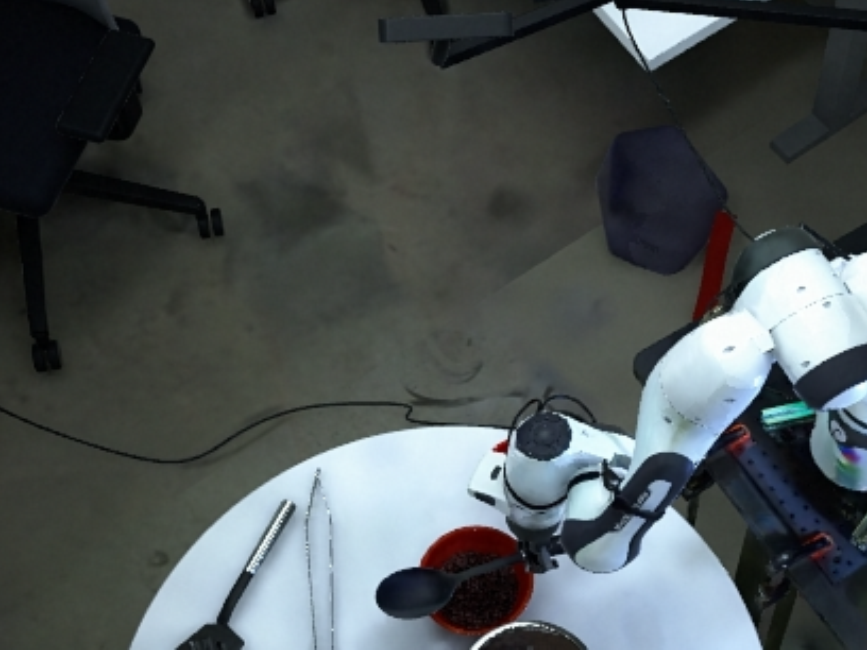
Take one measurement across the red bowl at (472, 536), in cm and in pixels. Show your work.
Actual size ≈ 12.4 cm
Edge pixels: (425, 553), (511, 536)
Apparent size = sqrt((511 - 425)^2 + (553 - 536)^2) = 88 px
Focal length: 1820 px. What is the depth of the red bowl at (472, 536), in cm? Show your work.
Distance from the camera = focal length * actual size / apparent size = 1820 * 12.4 / 88 = 256.5 cm
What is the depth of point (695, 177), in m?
3.694
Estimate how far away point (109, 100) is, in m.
3.217
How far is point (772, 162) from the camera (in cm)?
396.3
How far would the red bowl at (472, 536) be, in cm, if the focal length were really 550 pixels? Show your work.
Distance from the camera = focal length * actual size / apparent size = 550 * 12.4 / 88 = 77.5 cm
